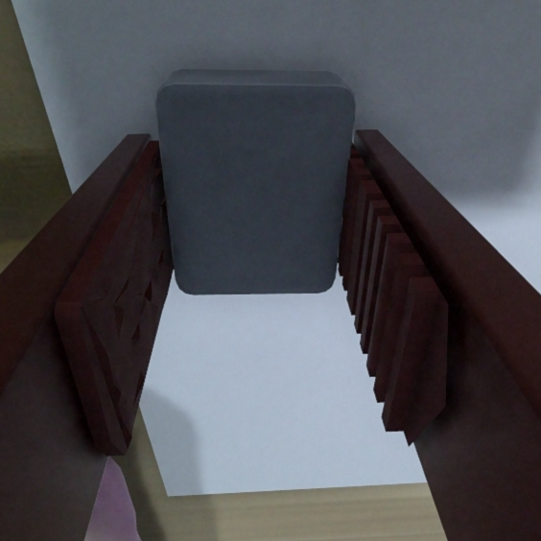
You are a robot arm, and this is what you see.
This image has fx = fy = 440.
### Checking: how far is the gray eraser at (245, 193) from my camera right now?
6.7 cm

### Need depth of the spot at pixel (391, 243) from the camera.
4.5 cm

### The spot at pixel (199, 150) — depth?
6.3 cm

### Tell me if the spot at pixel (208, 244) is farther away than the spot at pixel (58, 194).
no

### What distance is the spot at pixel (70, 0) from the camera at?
7.7 cm

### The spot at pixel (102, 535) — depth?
11.3 cm

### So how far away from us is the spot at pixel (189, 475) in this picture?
16.7 cm

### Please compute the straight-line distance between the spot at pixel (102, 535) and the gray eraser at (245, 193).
9.9 cm

